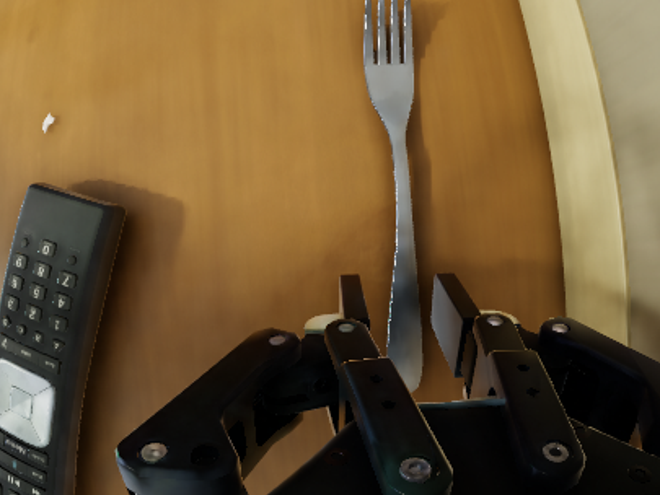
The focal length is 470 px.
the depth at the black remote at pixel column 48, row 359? About 168 mm.
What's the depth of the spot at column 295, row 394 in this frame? About 120 mm.
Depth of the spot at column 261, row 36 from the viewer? About 200 mm.
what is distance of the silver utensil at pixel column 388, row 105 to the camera About 194 mm.
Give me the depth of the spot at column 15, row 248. About 172 mm.
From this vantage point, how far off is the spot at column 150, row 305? About 196 mm.
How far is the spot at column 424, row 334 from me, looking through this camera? About 195 mm.
